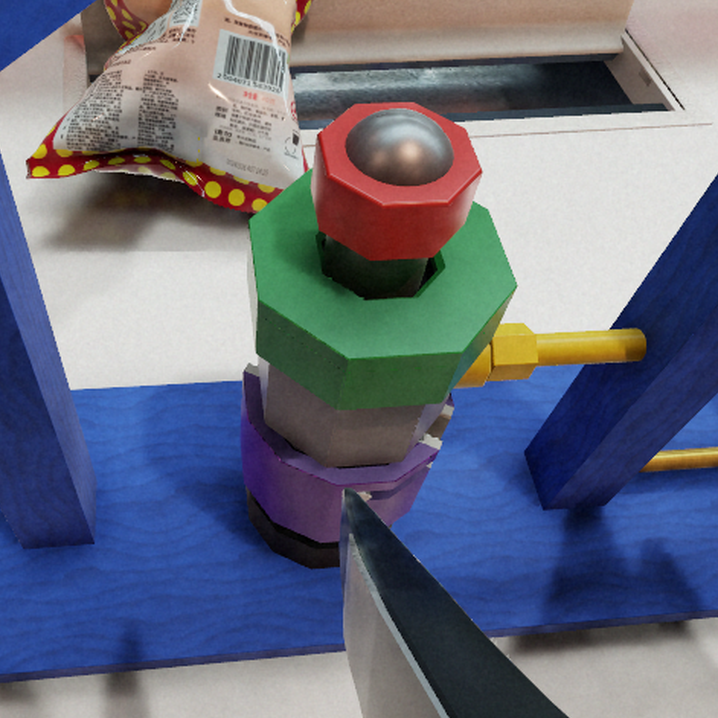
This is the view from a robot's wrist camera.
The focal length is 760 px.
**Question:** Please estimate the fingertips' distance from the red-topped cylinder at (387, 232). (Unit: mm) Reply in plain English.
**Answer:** The gap between the jaw tips and the red-topped cylinder at (387, 232) is about 81mm.

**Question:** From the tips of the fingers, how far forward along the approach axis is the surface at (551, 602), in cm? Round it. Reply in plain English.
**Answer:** The fingertips would draw level with the surface at (551, 602) after a forward move of 10cm.

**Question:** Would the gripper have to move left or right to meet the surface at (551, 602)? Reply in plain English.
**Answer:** Aligning the TCP with the surface at (551, 602) requires a shift to the right.

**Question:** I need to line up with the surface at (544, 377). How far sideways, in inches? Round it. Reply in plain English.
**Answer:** The off-center distance of the surface at (544, 377) from the gripper centerline is 6in right.

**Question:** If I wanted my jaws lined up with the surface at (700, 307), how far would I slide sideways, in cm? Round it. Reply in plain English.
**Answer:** The left/right gap between the gripper fingers and the surface at (700, 307) measures 14cm right.

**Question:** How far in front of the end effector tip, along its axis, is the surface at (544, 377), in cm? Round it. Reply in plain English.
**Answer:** In the gripper's forward direction, the gap from the tips to the surface at (544, 377) measures 19cm.

